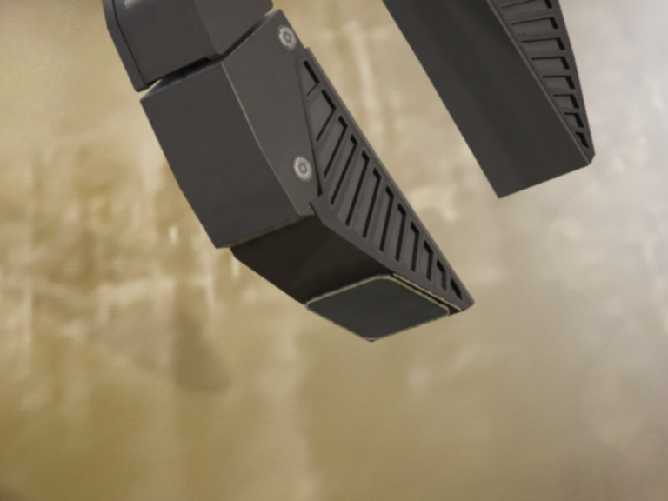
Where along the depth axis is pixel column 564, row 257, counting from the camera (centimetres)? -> around 77.7cm
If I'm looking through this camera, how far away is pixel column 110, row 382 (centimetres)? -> around 74.8cm
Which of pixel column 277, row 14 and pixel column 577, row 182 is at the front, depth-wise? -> pixel column 277, row 14
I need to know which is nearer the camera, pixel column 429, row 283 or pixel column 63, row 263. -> pixel column 429, row 283
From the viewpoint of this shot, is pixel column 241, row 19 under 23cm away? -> no
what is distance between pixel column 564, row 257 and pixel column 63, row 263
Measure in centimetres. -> around 15.0cm
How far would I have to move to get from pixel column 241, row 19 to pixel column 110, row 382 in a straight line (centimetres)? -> around 24.7cm
